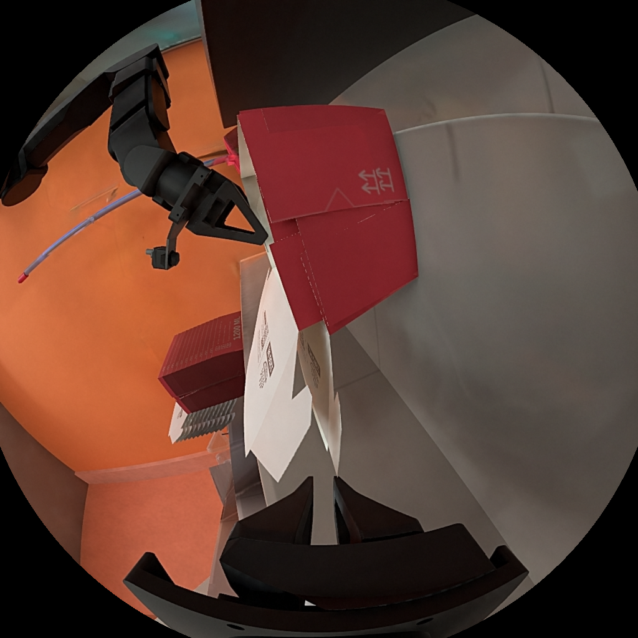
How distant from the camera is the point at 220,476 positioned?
614 mm

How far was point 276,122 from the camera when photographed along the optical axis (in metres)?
0.080

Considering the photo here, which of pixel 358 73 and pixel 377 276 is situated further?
pixel 358 73

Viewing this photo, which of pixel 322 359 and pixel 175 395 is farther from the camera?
pixel 175 395

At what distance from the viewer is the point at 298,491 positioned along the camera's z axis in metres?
0.086

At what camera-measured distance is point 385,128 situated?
9.6 centimetres

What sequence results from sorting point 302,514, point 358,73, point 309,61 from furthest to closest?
point 358,73 > point 309,61 > point 302,514

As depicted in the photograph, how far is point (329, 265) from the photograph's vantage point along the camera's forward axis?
11.7 cm

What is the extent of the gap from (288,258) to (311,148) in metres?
0.055

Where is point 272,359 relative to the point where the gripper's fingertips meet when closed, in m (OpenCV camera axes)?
(-0.036, -0.068, 0.052)

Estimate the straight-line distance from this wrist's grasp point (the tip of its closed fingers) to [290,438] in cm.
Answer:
4.8

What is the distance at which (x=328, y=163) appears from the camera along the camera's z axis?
9.6 centimetres

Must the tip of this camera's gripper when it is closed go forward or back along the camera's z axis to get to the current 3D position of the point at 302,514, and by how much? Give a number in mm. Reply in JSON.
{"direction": "back", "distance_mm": 54}

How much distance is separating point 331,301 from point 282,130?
0.090m

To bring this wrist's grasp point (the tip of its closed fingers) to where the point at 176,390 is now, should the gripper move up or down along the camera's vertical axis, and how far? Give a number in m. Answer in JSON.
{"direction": "down", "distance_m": 0.053}

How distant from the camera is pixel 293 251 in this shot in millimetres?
110

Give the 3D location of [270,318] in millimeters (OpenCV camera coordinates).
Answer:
(-44, -1, 212)

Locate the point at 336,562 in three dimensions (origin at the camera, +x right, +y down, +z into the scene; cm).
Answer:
(0.5, 6.2, 3.7)

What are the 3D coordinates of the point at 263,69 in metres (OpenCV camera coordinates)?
(-0.063, -0.281, 0.154)

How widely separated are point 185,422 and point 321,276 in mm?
518

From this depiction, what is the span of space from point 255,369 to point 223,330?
0.314m

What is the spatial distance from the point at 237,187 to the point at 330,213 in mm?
206

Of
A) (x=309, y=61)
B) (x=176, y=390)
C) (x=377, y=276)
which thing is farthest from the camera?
(x=176, y=390)

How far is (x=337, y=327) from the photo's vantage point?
0.135m

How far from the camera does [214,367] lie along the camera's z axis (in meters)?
0.419

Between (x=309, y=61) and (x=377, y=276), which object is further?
(x=309, y=61)
